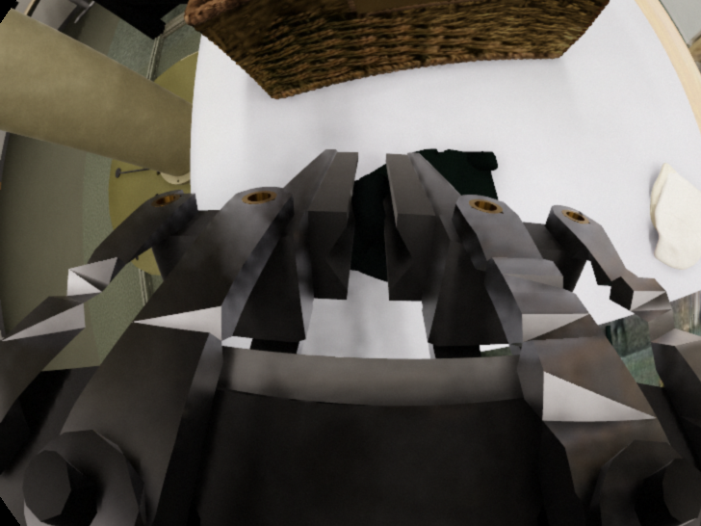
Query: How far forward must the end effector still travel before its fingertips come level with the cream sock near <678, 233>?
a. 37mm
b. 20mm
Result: a
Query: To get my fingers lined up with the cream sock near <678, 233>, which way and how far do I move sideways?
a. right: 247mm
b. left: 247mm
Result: a
